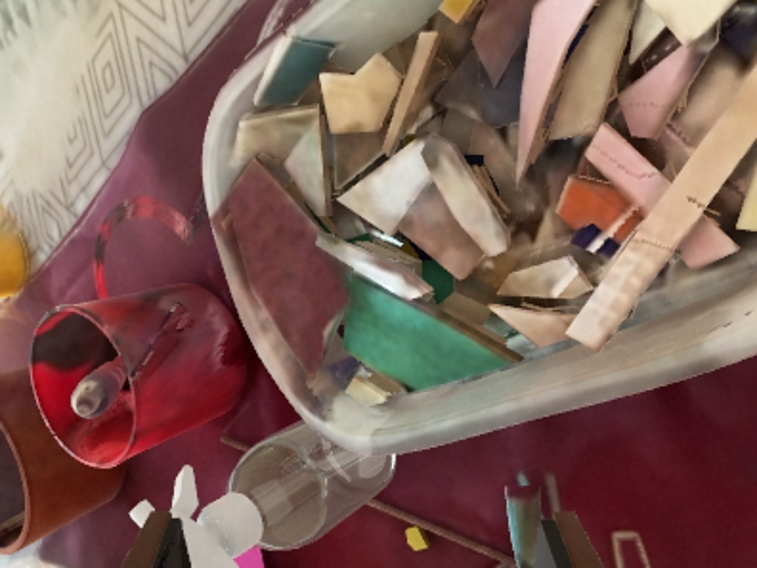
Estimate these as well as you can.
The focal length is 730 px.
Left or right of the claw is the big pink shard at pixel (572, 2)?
right
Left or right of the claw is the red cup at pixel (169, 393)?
left
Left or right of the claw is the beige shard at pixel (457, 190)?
right
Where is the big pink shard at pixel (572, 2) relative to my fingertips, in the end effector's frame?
right by 3.1 inches, up by 4.2 inches and forward by 7.0 inches
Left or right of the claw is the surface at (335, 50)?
left
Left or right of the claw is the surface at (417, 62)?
right
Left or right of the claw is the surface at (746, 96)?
right
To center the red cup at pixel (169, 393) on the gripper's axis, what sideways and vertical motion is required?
left by 4.2 inches and down by 3.6 inches
